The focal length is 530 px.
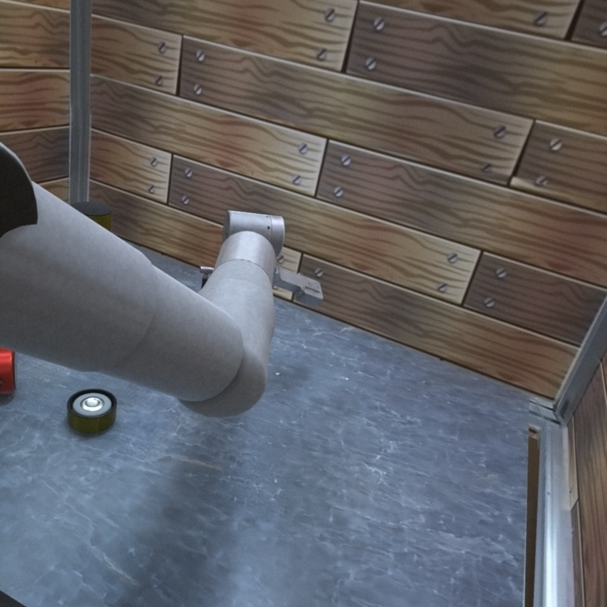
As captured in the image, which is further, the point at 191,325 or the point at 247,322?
the point at 247,322

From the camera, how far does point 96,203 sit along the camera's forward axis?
906mm

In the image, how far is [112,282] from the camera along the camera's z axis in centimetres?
30.6

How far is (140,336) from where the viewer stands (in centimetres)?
33.5

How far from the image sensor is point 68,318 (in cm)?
28.8

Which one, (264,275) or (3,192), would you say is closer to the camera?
(3,192)

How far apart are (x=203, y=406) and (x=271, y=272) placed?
0.738 feet

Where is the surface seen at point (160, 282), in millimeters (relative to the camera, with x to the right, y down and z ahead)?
(-96, -14, 359)

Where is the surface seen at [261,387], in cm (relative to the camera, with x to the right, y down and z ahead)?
(-3.7, 7.4, 46.9)

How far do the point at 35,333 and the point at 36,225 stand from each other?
0.195 ft

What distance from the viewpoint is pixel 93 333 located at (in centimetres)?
30.7

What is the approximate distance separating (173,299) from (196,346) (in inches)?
1.69

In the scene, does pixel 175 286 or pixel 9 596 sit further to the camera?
pixel 9 596

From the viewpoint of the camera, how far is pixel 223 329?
424mm

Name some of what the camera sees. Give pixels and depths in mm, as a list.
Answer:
- olive-yellow thermos lid (80, 407): 738 mm

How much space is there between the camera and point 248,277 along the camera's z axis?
571 mm

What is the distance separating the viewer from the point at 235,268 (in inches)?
23.09

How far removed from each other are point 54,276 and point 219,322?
0.535 ft
